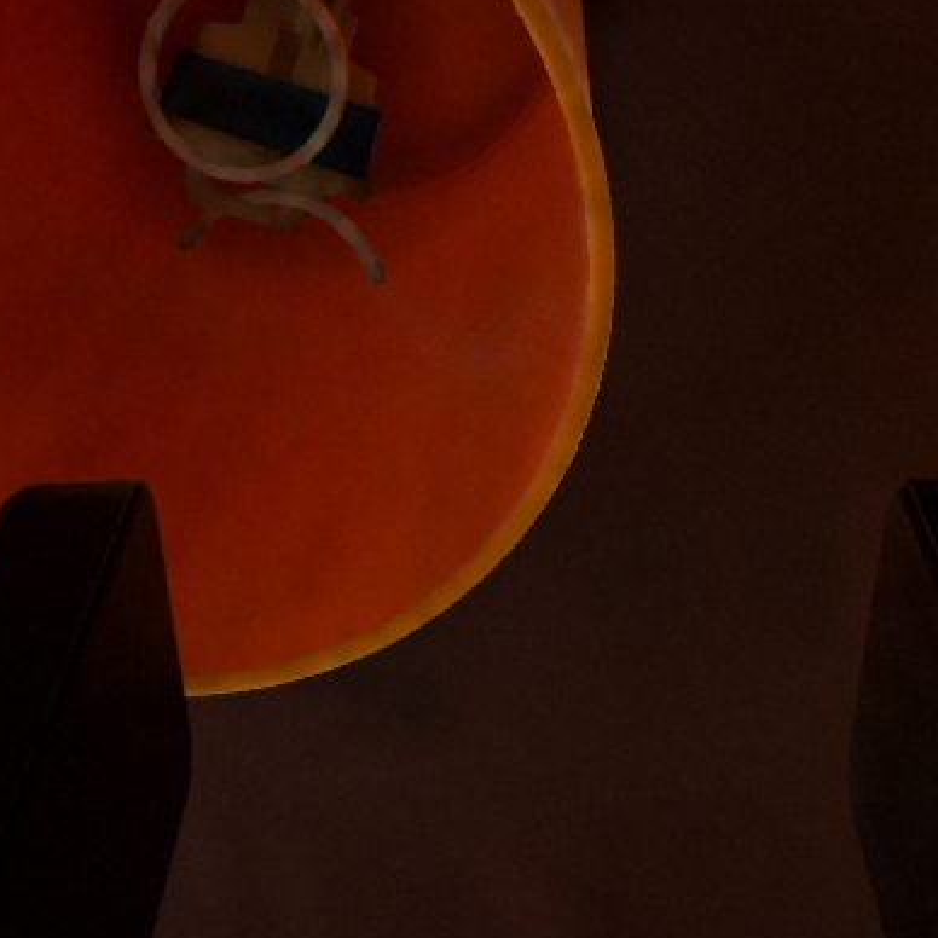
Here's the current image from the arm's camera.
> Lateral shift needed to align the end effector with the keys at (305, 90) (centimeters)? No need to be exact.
2 centimeters left
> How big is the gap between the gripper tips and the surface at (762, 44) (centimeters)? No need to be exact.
About 12 centimeters
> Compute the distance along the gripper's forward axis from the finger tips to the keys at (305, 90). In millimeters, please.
About 100 millimeters
